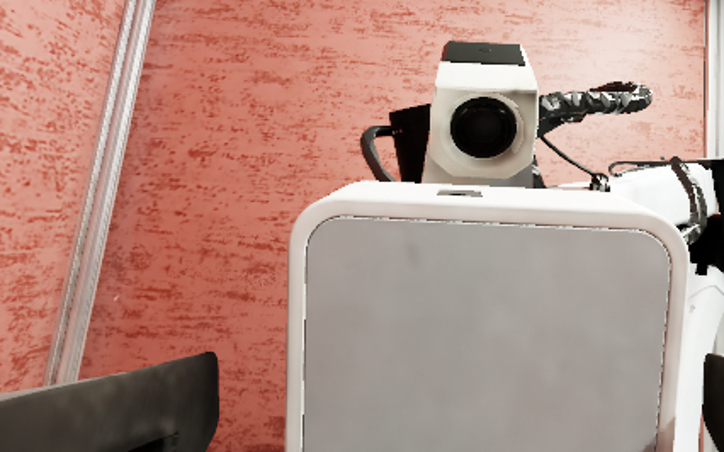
Depth reading at the point at (349, 318)? [cm] Digits only. -> 8.1
Which of the point at (332, 391) and the point at (707, 51) is the camera farther from? -> point at (707, 51)
Tell me the distance from the viewpoint to the point at (549, 277). [cm] Digits only. -> 7.1
how far away is the point at (339, 449) from the point at (349, 318)
[cm] Digits only. -> 2.4
Need depth of the point at (345, 259) from the camera. [cm] Digits only. -> 7.9
Please give distance of the point at (390, 333) from the point at (707, 51). [cm] Digits only. -> 86.2
